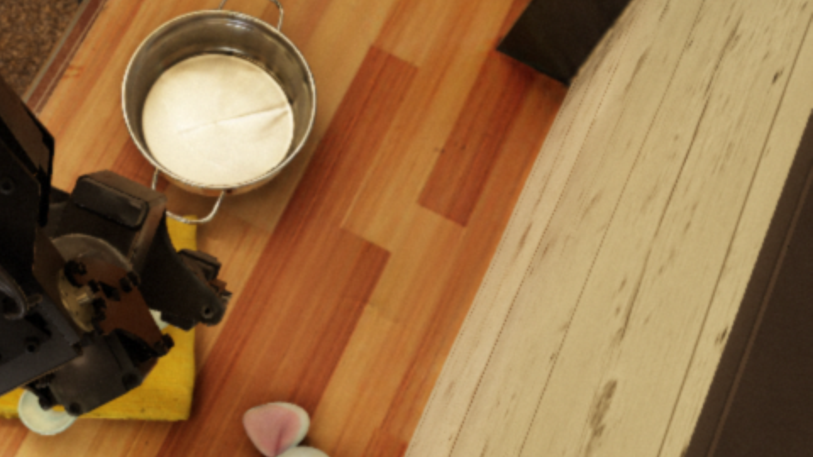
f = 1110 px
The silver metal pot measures 0.097 metres across.
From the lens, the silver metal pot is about 0.581 metres away.
